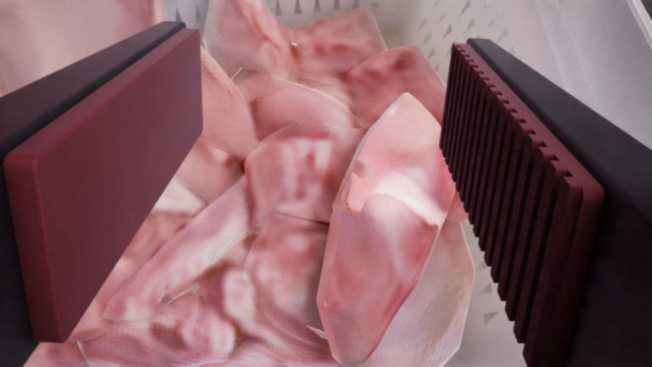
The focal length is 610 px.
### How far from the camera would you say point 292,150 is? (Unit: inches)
9.2 inches

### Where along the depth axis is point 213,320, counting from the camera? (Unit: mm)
230 millimeters

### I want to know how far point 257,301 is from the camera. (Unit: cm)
23.5 centimeters

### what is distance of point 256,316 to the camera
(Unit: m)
0.237 meters

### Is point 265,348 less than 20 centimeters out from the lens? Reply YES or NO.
NO

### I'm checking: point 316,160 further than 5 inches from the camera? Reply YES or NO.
YES

